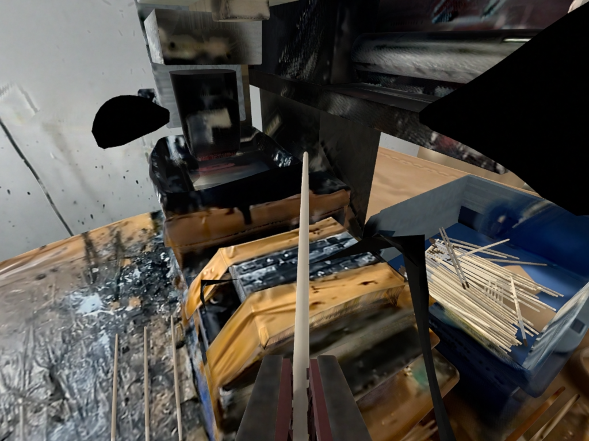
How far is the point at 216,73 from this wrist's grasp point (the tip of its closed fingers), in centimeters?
26.5

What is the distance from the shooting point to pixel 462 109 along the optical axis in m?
0.015

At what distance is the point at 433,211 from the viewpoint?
0.627 m

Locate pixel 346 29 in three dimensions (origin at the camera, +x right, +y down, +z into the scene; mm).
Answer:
(43, -157, 223)

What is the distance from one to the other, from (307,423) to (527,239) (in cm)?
73.0

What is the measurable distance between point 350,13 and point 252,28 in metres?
0.080

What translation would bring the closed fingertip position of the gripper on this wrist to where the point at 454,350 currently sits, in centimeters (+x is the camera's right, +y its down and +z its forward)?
(24.3, 15.2, 33.9)

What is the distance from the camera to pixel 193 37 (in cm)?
19.7

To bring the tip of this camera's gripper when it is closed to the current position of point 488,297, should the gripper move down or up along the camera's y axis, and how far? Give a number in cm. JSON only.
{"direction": "down", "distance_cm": 8.6}

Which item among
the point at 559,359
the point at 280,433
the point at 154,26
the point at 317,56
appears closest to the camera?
the point at 280,433

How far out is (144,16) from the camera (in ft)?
0.946

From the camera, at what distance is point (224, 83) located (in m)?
0.259

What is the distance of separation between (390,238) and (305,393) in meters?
0.076

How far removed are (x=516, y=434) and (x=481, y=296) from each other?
20.2 centimetres

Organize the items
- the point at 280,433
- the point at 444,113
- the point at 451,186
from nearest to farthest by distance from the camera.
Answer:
the point at 444,113 < the point at 280,433 < the point at 451,186

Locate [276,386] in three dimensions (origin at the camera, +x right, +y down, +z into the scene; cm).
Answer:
(-0.4, 3.7, 6.0)

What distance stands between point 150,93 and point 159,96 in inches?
0.42

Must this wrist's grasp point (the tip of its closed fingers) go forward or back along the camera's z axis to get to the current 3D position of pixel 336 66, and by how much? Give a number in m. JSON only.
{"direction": "forward", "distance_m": 0.158}

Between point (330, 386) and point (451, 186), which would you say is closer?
point (330, 386)

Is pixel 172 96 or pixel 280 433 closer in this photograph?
pixel 280 433

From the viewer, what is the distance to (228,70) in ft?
0.903

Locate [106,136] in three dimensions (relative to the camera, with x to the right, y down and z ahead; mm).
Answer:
(-10, -5, 15)

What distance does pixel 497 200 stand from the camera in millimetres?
619

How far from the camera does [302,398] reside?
0.075 m

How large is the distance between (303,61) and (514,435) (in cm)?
48.3

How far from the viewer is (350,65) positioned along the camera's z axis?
240 mm

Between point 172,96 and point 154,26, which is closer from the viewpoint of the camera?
point 154,26
